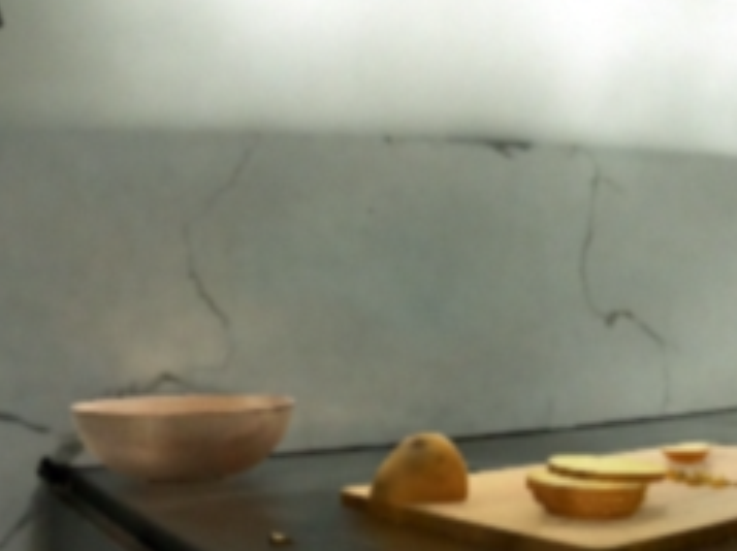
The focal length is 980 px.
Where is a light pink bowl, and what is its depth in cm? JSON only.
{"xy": [153, 450], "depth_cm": 66.7}
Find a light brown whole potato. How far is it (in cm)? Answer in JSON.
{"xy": [425, 462], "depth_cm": 52.5}
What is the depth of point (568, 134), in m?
1.03
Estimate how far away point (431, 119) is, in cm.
96.5
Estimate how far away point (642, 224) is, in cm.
106.4
